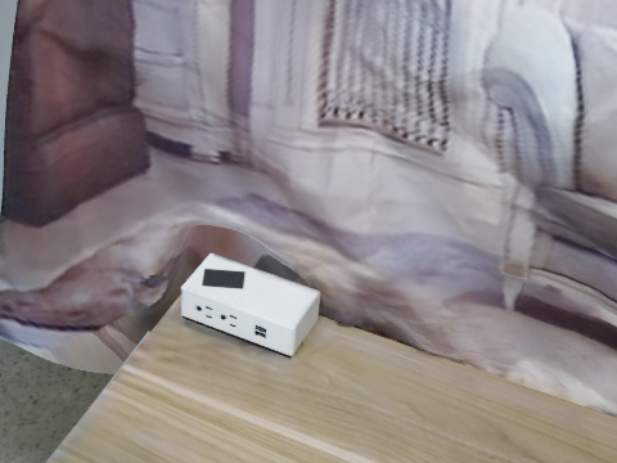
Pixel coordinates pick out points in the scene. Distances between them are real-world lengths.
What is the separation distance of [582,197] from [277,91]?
312 millimetres

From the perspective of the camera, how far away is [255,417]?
1.194m

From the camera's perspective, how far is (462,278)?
48.68 inches

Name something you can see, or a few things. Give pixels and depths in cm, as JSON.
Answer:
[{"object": "white box", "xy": [252, 297], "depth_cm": 126.5}]

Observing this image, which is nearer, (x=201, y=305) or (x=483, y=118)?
(x=483, y=118)

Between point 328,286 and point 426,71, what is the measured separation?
0.310 meters

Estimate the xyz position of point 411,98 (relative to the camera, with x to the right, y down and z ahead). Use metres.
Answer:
(0.100, -0.128, 1.109)

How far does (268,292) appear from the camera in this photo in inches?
50.16

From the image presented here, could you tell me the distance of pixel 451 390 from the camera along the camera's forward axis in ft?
4.074

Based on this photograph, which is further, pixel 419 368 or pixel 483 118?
pixel 419 368

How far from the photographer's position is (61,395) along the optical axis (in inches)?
92.35

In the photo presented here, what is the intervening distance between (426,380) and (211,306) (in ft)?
0.815

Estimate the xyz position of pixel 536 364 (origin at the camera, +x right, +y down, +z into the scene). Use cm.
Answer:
(25.1, 14.7, 126.6)

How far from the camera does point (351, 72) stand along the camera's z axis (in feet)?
3.754

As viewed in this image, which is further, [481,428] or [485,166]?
[481,428]

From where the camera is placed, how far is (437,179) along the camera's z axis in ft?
3.835

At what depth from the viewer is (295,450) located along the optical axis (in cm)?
116.3

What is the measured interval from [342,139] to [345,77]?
6.5cm
